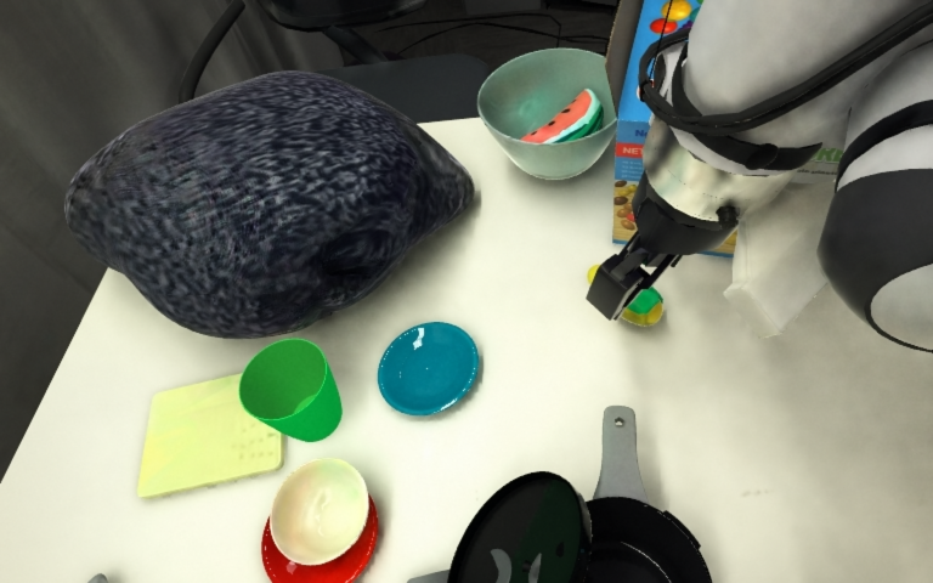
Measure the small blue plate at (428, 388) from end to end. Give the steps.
Real size: about 9.8 cm
Edges: (391, 405), (465, 331)
Size in the image = sqrt((465 - 391)^2 + (405 - 331)^2) = 105 px
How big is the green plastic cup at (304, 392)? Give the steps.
Real size: about 9.3 cm
Edges: (250, 362), (342, 413)
Size in the image = sqrt((342 - 250)^2 + (413 - 362)^2) = 105 px
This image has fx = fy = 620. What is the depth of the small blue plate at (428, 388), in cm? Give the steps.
Distance = focal length * real size / size in the image = 620 * 9.8 / 105 = 57.9 cm
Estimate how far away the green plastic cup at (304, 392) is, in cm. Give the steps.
Distance = focal length * real size / size in the image = 620 * 9.3 / 105 = 54.9 cm
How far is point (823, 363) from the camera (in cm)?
53.0
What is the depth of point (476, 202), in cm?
71.3
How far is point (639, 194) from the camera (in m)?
0.433
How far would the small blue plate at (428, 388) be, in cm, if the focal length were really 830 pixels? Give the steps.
Distance = focal length * real size / size in the image = 830 * 9.8 / 105 = 77.5 cm
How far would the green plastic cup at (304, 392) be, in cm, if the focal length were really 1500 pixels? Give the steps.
Distance = focal length * real size / size in the image = 1500 * 9.3 / 105 = 132.9 cm
